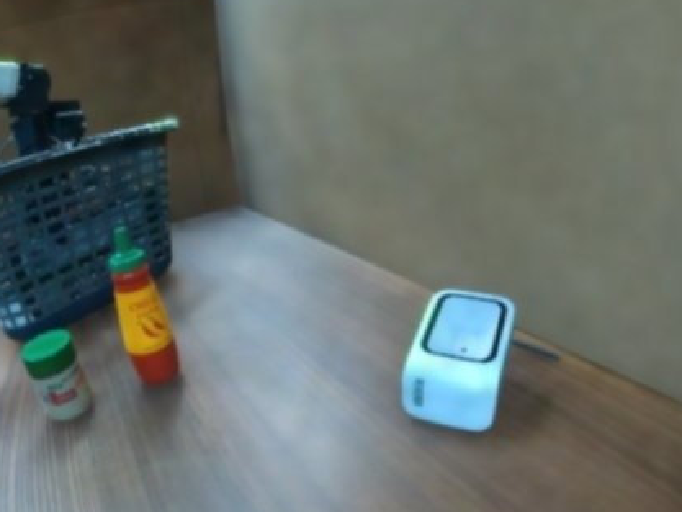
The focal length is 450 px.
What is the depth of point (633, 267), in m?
0.424
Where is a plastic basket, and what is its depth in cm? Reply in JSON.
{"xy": [13, 172], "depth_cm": 41.9}
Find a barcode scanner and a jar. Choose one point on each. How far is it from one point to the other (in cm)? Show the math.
Barcode scanner: at (473, 336), depth ≈ 45.9 cm
Jar: at (59, 399), depth ≈ 37.1 cm
Difference in the image plane ≈ 45.2 cm
Depth difference = 45.9 - 37.1 = 8.8 cm
Straight-line distance = √(difference in the image plane² + depth difference²) = √(45.2² + 8.8²) = 46.0 cm
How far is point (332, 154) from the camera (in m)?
0.771
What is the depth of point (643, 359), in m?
0.447
